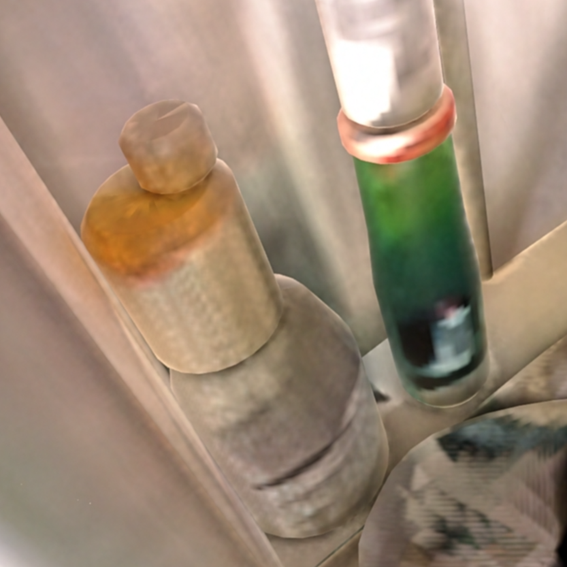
What's the range from the camera to the green bottle at pixel (400, 185)? 26.2 centimeters
In this picture, how far from the camera is the point at (535, 540)? 22.6 centimeters
How far is the point at (370, 284) beyond the point at (223, 270) as seen from the camera? 22.1 centimeters
So how far away from us is the point at (269, 477) in this picture? 28.6 centimeters
In the actual world, the point at (150, 341) is how far from the green bottle at pixel (400, 185)? 10.5 centimeters
How far away from the viewer does the point at (352, 529) sit? 32.8 centimeters
How far does the camera sit from the point at (150, 341)? 26.1 centimeters
